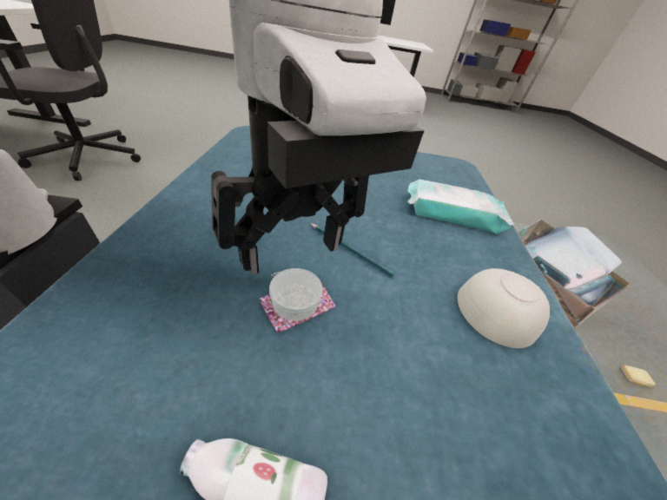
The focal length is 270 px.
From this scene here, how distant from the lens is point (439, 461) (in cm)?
25.2

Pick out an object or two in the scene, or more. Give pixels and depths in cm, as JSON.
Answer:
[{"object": "pink patterned rectangle", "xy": [279, 325], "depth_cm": 32.9}]

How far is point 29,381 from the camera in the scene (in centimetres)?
25.5

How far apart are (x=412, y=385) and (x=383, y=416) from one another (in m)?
0.049

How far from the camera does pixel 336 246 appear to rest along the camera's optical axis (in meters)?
0.310

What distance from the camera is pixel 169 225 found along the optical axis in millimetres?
435

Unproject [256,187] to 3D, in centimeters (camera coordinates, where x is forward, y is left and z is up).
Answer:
(21.2, 5.9, 4.9)

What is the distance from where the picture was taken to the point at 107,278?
0.348 metres

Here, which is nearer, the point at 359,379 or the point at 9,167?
the point at 359,379

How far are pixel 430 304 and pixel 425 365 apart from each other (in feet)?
0.308

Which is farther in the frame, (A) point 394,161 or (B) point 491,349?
(B) point 491,349

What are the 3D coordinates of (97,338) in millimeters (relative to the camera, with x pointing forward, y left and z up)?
(292, 251, -95)

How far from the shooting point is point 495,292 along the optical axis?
35.0cm

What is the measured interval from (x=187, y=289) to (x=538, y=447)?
0.425 meters

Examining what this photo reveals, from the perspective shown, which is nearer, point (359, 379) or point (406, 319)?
point (359, 379)

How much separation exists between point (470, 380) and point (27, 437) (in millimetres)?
419

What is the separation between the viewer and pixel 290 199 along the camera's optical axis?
0.223 m

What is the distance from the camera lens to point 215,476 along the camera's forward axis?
195mm
